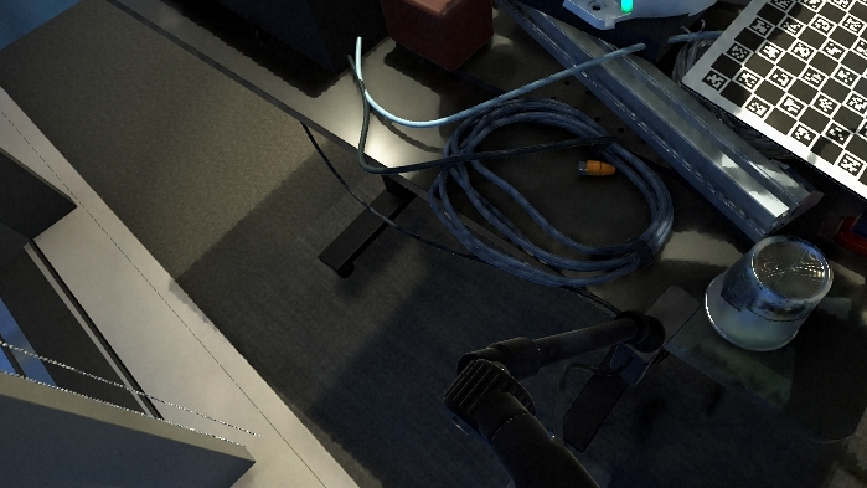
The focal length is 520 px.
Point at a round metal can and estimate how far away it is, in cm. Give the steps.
Pixel: (765, 297)
Endpoints: (724, 338), (816, 246)
Size in pixels = sqrt((816 - 724)^2 + (338 - 246)^2) = 130 px
True size: about 9.2 cm
Distance = focal length * true size / size in pixels = 520 * 9.2 / 130 = 36.8 cm
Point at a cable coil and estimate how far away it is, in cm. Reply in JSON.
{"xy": [560, 116], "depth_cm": 49.2}
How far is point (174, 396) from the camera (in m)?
1.25
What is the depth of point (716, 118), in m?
0.45
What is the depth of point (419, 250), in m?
1.40
